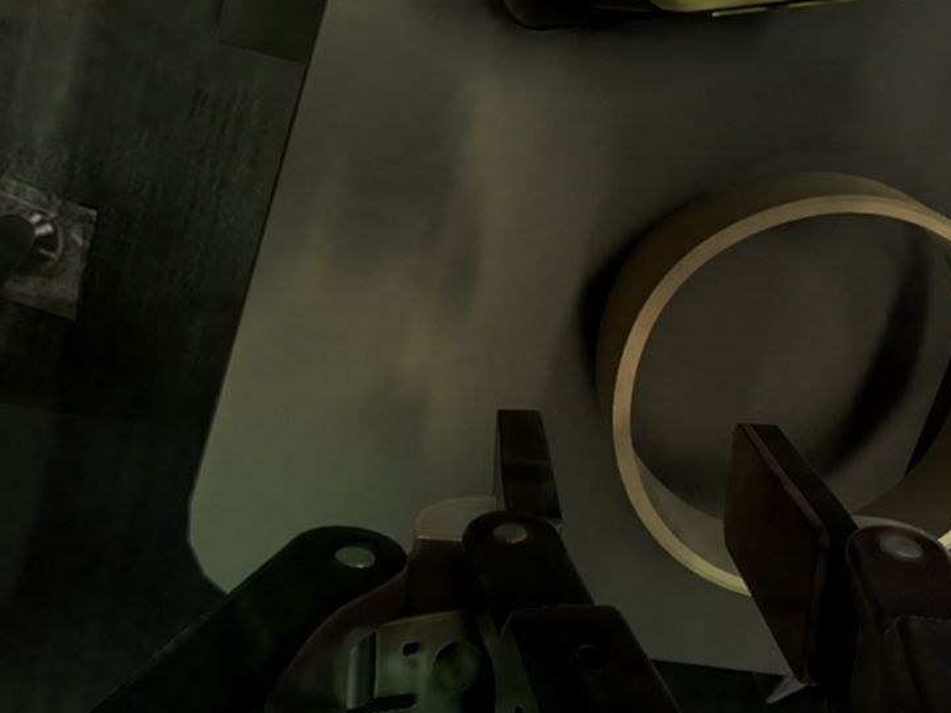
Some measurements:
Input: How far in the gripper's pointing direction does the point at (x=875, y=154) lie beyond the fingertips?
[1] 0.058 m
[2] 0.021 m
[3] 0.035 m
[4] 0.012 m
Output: [1]
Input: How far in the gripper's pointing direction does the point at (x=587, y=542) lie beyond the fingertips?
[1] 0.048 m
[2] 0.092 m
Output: [1]
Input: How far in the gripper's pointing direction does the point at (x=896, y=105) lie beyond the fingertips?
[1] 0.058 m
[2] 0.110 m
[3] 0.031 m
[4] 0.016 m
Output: [1]
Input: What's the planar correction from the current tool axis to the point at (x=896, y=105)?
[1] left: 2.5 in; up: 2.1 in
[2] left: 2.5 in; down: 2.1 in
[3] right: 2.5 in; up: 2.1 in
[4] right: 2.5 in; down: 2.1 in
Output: [3]
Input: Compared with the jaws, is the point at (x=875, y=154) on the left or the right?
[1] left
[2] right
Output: [2]
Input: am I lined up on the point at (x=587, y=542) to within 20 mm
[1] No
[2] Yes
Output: [1]
